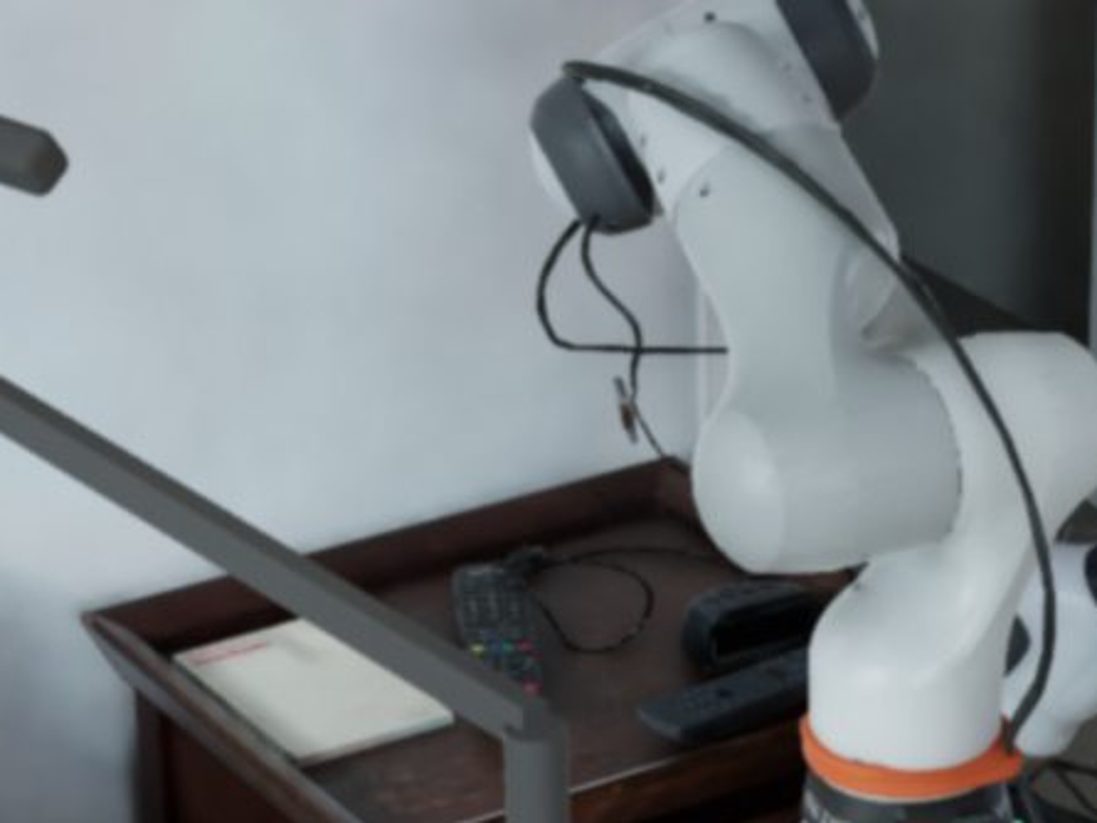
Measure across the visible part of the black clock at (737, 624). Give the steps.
Real size ≈ 10.1 cm
Opposite edges: (680, 640), (815, 604)
Apparent size = √((815 - 680)² + (640 - 604)²) = 140 px
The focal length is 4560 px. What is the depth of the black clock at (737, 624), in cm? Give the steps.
Depth = focal length · real size / apparent size = 4560 · 10.1 / 140 = 329.0 cm
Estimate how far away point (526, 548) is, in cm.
340.7
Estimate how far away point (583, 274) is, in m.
3.461
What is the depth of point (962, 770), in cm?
257.0
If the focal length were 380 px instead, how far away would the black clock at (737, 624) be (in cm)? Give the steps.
Depth = focal length · real size / apparent size = 380 · 10.1 / 140 = 27.4 cm
